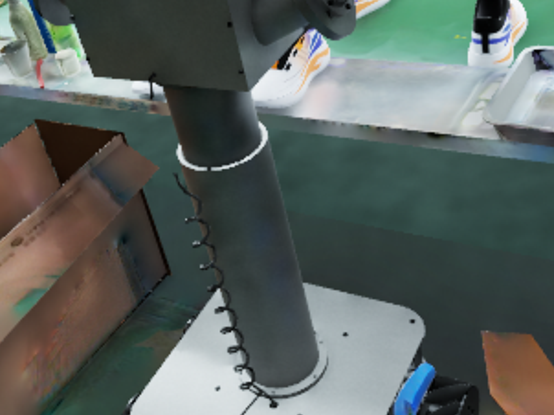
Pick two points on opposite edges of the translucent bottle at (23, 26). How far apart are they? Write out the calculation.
Physical size: about 15.1 cm
Edges: (14, 7), (41, 60)
Size in the image = sqrt((41 - 14)^2 + (60 - 7)^2) = 59 px
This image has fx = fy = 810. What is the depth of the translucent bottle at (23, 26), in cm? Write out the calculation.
Distance from the camera = focal length * physical size / size in the image = 810 * 15.1 / 59 = 207.3 cm
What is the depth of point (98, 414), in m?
2.055
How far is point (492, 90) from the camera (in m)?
1.476
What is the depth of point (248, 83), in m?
1.126
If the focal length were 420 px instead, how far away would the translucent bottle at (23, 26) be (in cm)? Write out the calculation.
Distance from the camera = focal length * physical size / size in the image = 420 * 15.1 / 59 = 107.5 cm
